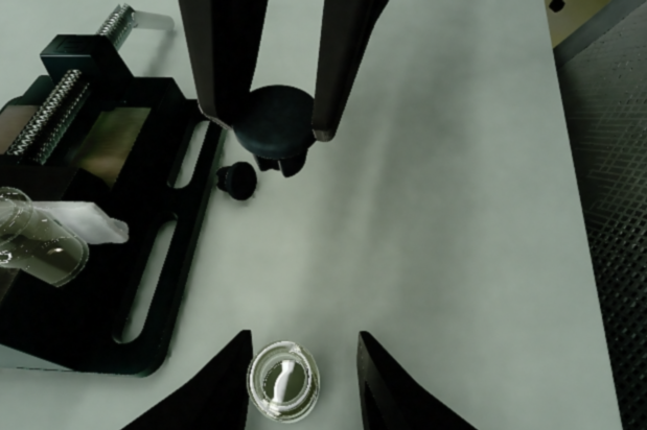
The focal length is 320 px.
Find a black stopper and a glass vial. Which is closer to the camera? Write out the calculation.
Black stopper: at (277, 108), depth ≈ 6.6 cm
Glass vial: at (280, 367), depth ≈ 11.6 cm
Comparison: 6.6 < 11.6
Closer to the camera: black stopper
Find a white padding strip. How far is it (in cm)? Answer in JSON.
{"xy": [96, 225], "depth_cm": 10.8}
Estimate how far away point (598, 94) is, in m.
0.198
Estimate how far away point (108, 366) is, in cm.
11.1
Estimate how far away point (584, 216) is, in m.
0.181
